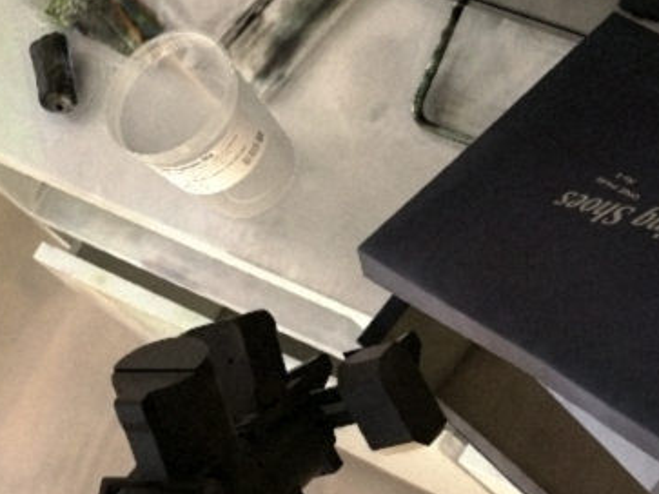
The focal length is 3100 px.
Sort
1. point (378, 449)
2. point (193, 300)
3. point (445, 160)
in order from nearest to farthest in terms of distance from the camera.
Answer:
point (378, 449) < point (445, 160) < point (193, 300)

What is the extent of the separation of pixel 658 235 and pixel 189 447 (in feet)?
1.669

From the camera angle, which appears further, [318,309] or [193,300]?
[193,300]

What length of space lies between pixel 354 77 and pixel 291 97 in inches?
2.32

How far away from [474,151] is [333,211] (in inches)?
11.37

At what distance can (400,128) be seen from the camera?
247.1 centimetres

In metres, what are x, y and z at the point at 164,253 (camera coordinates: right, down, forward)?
(-0.149, 0.006, 2.800)

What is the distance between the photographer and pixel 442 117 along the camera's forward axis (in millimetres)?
2455

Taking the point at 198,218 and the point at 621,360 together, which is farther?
the point at 198,218

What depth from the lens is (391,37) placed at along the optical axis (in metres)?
2.518

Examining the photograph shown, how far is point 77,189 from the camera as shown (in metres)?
2.619

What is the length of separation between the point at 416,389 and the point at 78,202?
1.144 m

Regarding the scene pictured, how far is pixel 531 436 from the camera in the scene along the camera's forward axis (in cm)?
228.0

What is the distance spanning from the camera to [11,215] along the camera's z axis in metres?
3.495

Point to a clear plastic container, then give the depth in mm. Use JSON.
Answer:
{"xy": [180, 86], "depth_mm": 2492}

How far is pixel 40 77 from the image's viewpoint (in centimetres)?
264.4

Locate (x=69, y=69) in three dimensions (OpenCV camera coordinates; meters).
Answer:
(-0.222, -0.151, 2.648)

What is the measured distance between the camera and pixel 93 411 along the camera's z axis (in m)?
3.308
